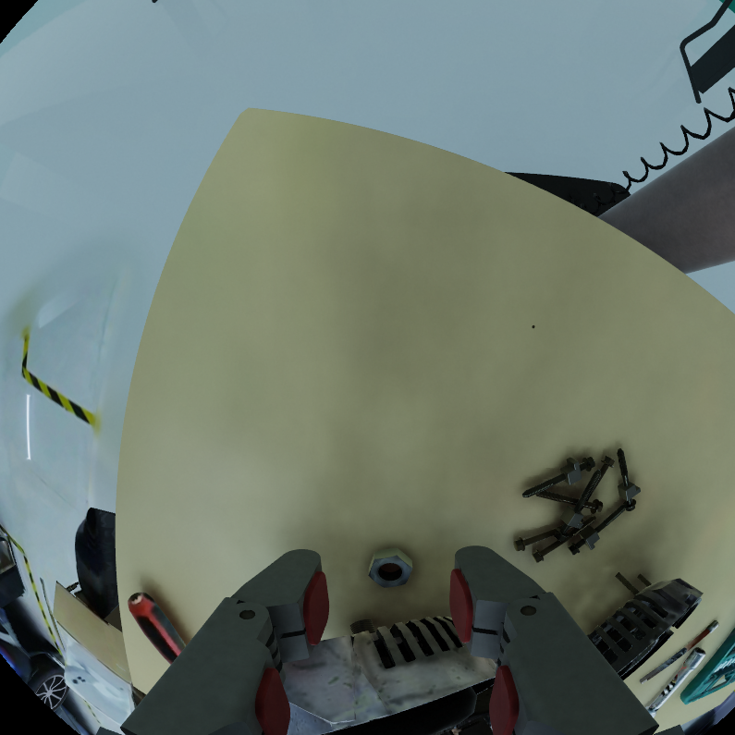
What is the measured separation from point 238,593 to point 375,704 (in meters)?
0.08

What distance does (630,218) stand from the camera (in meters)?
0.37

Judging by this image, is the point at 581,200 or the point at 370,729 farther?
the point at 581,200

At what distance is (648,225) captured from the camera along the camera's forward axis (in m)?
0.34

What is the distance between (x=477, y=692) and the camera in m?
0.15

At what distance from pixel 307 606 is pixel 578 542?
7.03 inches

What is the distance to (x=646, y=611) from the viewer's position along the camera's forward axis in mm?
123

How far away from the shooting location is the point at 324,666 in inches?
4.67

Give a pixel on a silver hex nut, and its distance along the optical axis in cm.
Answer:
[384,556], 18.5 cm

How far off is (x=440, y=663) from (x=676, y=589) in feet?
0.54

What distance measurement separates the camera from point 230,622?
0.09 m

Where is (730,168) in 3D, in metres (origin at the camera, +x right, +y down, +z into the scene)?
(0.380, -0.205, 0.163)

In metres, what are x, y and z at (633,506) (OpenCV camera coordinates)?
(0.178, 0.098, 0.169)

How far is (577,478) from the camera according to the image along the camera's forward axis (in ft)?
0.56

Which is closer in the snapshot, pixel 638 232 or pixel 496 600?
pixel 496 600

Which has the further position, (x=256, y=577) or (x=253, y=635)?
(x=256, y=577)

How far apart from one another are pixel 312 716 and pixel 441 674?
6.5cm

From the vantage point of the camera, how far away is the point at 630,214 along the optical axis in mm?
370
